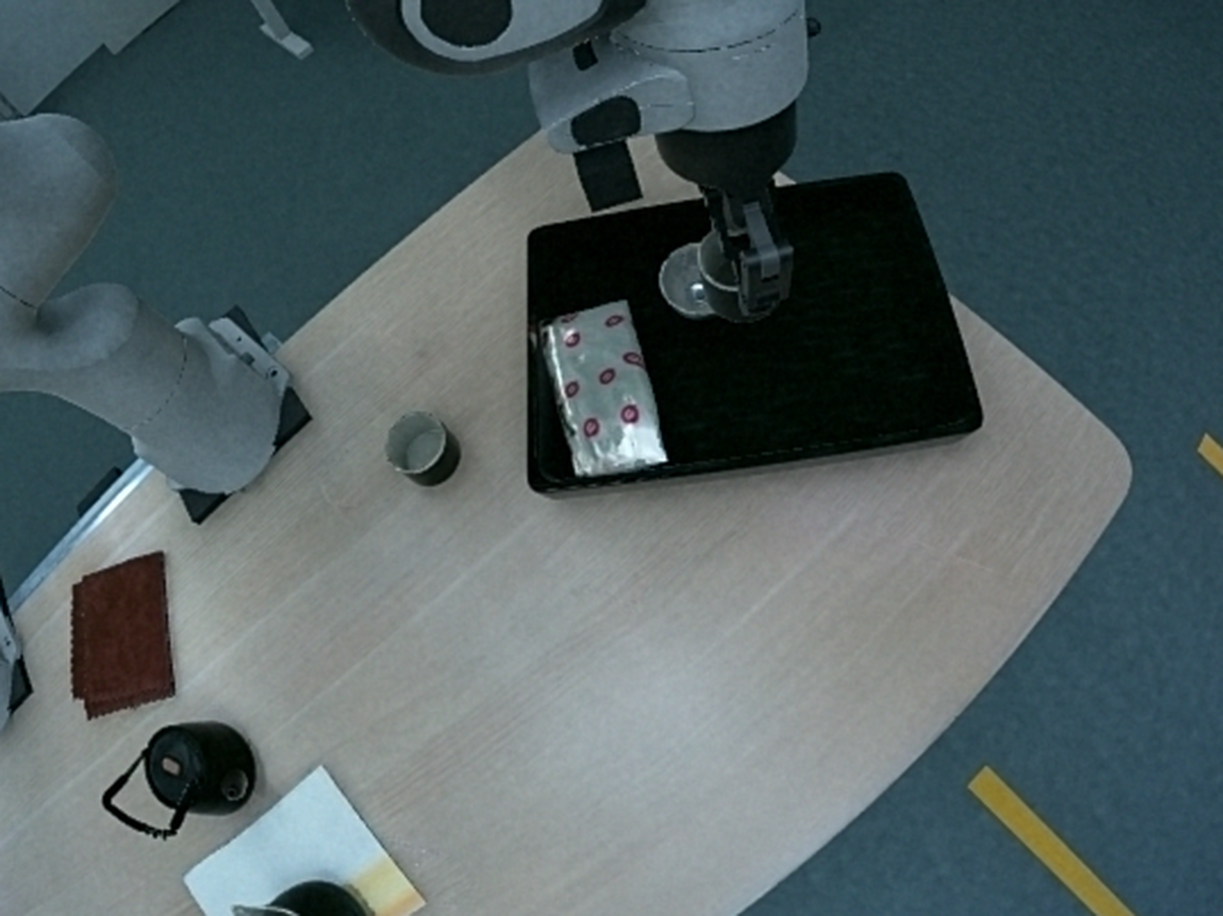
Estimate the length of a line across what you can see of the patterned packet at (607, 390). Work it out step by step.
Physical span ≈ 7.7 cm
Opposite edges: (557, 403), (650, 379)
Span in the image = √((650 − 557)² + (403 − 379)²) = 96 px
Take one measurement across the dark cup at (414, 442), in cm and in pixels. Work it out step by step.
Physical span ≈ 6.8 cm
Opposite edges: (395, 422), (449, 477)
Span in the image = √((449 − 395)² + (477 − 422)²) = 77 px
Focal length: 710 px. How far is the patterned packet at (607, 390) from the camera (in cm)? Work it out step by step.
Depth = focal length × physical span / span in the image = 710 × 7.7 / 96 = 56.9 cm
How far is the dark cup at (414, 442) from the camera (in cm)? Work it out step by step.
Depth = focal length × physical span / span in the image = 710 × 6.8 / 77 = 62.7 cm
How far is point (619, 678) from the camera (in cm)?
51.2
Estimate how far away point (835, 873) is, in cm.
105.1
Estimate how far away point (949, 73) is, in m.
1.821
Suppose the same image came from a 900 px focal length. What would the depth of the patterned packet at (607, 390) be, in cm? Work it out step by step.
Depth = focal length × physical span / span in the image = 900 × 7.7 / 96 = 72.2 cm
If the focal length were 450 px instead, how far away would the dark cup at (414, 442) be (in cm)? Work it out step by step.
Depth = focal length × physical span / span in the image = 450 × 6.8 / 77 = 39.7 cm
